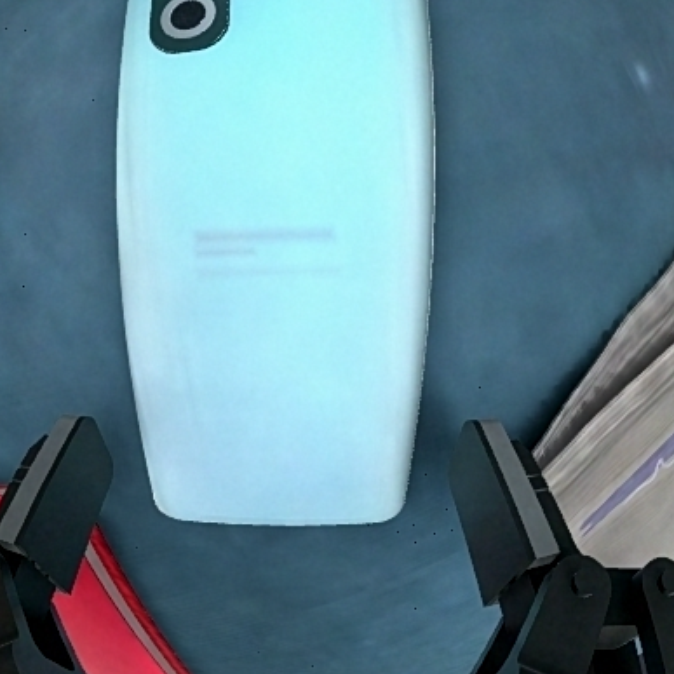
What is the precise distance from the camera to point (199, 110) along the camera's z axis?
0.236 feet

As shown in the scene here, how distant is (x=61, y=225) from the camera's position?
0.083 meters

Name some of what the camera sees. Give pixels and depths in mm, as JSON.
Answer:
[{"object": "light blue smartphone", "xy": [323, 291], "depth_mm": 86}]

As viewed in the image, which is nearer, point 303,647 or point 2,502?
point 2,502

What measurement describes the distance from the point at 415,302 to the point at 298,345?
0.091 feet

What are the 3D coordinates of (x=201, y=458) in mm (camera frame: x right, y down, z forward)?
(-34, 31, 95)

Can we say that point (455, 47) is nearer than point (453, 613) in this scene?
Yes

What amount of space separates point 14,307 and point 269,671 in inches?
7.45

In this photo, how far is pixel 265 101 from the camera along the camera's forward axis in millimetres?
73

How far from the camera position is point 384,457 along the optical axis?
0.099m

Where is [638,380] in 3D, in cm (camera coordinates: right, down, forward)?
(9.0, 1.4, 9.7)

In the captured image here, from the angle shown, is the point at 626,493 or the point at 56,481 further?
the point at 626,493

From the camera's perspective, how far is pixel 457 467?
0.090m

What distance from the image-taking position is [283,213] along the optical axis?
0.263 feet

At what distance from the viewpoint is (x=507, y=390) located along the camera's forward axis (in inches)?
4.24

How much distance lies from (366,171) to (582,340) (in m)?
0.081

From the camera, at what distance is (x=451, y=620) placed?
0.462 feet

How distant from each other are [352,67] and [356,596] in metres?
0.164
